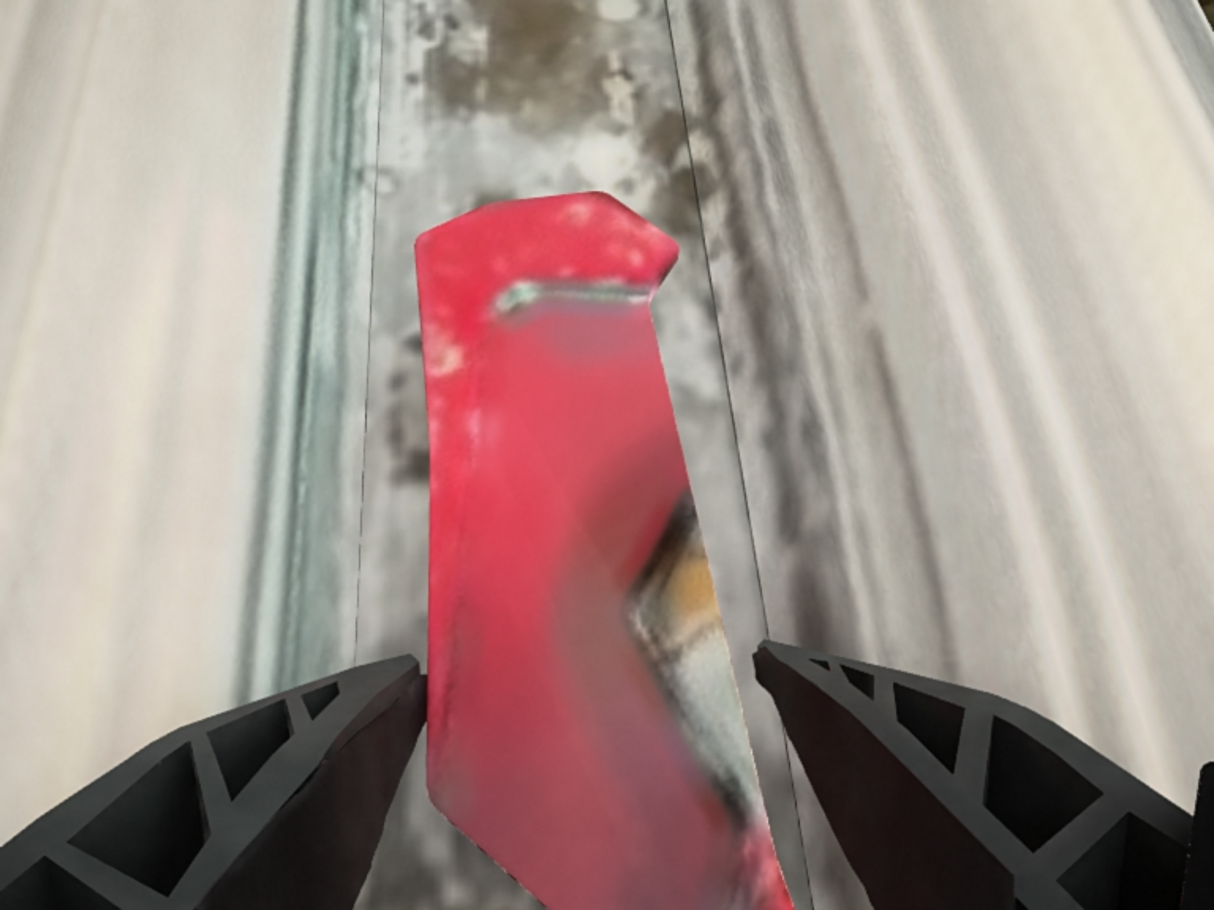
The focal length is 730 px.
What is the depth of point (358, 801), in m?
0.086
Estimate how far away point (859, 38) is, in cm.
18.8
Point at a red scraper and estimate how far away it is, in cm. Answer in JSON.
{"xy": [607, 798], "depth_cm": 11.1}
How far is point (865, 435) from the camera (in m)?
0.161
